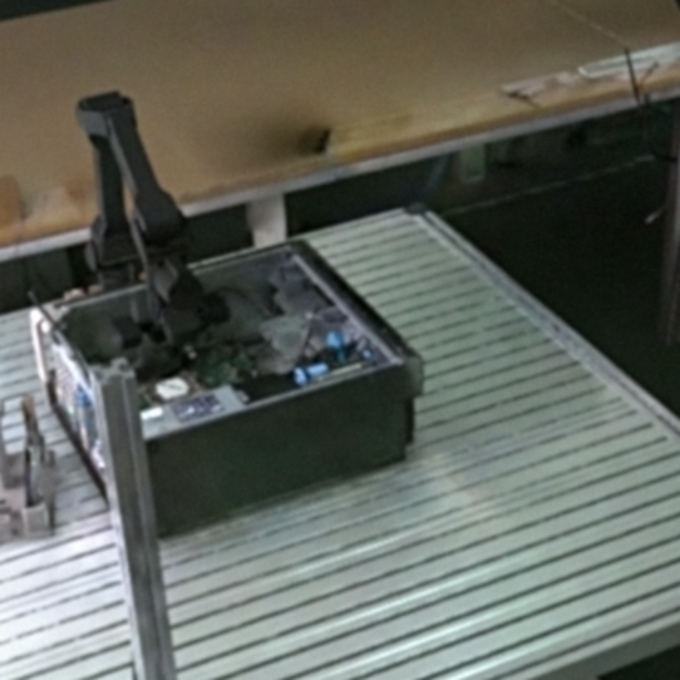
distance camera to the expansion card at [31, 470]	2.31m.
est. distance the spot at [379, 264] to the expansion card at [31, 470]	0.86m.
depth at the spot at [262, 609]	2.16m.
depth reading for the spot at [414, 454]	2.43m.
